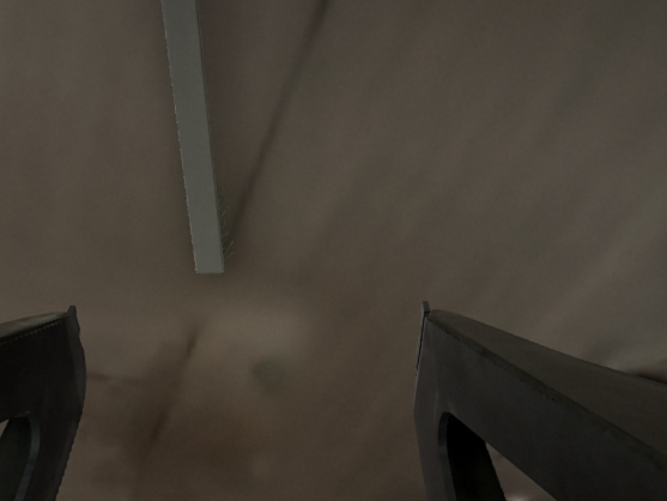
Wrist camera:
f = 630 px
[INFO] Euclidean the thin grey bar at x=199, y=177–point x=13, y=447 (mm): 152
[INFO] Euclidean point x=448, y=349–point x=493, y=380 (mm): 15
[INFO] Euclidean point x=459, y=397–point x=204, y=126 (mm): 163
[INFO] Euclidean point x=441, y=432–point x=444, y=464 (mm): 4
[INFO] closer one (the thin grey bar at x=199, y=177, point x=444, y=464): point x=444, y=464
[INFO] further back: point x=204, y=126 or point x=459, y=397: point x=204, y=126
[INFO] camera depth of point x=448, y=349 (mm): 77
